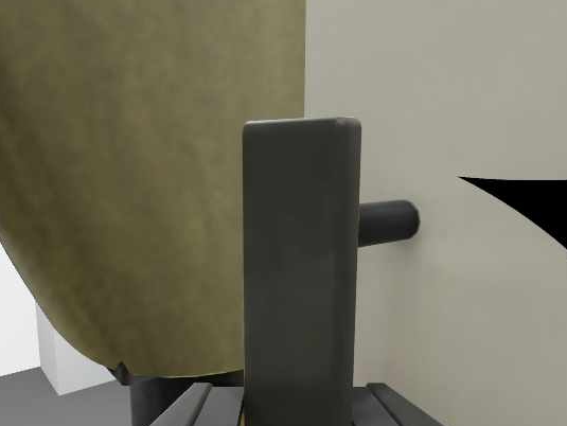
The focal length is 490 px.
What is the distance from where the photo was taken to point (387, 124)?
115 millimetres

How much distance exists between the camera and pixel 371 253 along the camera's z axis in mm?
122

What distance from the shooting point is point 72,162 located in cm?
15.5

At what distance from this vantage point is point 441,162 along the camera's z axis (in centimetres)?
10.4

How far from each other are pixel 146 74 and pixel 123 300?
7.7cm

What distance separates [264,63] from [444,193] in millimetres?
95

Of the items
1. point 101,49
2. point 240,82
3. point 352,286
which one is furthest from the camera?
point 240,82

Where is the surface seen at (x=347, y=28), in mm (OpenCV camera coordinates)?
(15, -45, 123)

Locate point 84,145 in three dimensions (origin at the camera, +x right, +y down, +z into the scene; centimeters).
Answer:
(-6.3, -2.1, 15.4)

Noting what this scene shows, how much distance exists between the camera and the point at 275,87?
0.588 feet

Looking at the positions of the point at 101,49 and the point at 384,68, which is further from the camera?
the point at 101,49

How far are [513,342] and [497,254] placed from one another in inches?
0.67

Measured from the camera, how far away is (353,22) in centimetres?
12.1

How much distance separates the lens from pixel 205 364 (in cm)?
18.6

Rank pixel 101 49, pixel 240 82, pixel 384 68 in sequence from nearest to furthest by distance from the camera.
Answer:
pixel 384 68 < pixel 101 49 < pixel 240 82

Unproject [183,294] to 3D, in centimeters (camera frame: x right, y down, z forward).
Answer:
(-3.6, 2.9, 17.6)

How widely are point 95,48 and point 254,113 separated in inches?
2.19

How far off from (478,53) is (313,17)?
5.1 cm

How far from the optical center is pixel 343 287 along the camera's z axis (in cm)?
8.3

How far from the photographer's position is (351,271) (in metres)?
0.08

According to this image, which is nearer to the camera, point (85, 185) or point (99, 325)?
point (85, 185)

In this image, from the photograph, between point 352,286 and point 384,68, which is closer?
point 352,286

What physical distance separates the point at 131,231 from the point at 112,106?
4.1 centimetres
